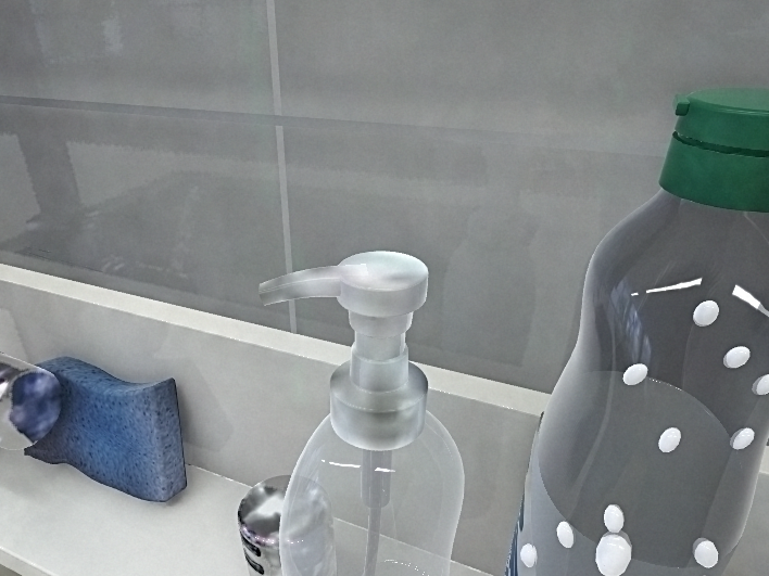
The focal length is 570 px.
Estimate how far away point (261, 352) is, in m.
0.28
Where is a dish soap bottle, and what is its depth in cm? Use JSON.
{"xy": [734, 316], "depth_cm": 10.9}
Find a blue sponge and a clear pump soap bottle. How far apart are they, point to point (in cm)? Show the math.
Blue sponge: pixel (106, 445), depth ≈ 32.9 cm
Clear pump soap bottle: pixel (344, 571), depth ≈ 17.0 cm
Difference in the image plane ≈ 13.3 cm
Depth difference = 32.9 - 17.0 = 15.9 cm
Straight-line distance = sqrt(difference in the image plane^2 + depth difference^2) = sqrt(13.3^2 + 15.9^2) = 20.7 cm
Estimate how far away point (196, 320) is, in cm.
29.4
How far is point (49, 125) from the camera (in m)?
0.28
